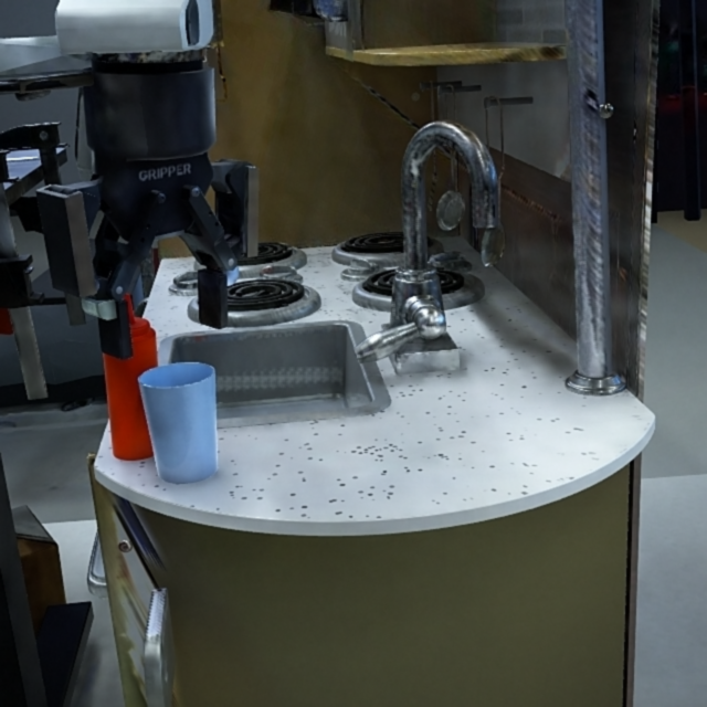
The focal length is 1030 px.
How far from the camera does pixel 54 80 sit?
21.36 inches

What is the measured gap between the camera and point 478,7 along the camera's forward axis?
0.95 metres

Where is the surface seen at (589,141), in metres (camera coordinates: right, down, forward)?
(0.162, -0.145, 0.706)

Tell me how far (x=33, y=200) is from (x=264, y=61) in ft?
1.07

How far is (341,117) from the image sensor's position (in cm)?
127.3

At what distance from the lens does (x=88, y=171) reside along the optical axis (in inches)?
71.22

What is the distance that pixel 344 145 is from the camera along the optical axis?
1283mm

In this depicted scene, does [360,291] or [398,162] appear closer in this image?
[360,291]

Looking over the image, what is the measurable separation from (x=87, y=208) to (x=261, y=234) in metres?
0.75

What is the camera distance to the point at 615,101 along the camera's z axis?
0.74m

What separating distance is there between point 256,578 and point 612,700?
0.31 m

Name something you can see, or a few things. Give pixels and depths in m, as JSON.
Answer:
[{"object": "tap spout", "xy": [419, 143], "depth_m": 0.792}, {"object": "hanging utensil", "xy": [489, 244], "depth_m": 0.902}, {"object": "faucet handle", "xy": [378, 345], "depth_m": 0.800}, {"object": "blue cup", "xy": [192, 421], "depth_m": 0.632}]

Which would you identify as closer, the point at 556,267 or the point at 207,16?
the point at 207,16

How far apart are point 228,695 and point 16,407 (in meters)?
1.83

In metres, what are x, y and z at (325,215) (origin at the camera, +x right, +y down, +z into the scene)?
(-0.036, -0.175, 1.306)

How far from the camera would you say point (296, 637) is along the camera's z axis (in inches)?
30.69

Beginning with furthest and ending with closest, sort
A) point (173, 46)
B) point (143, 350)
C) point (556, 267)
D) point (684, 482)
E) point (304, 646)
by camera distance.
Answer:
point (684, 482), point (556, 267), point (304, 646), point (143, 350), point (173, 46)

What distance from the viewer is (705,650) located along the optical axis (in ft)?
4.55
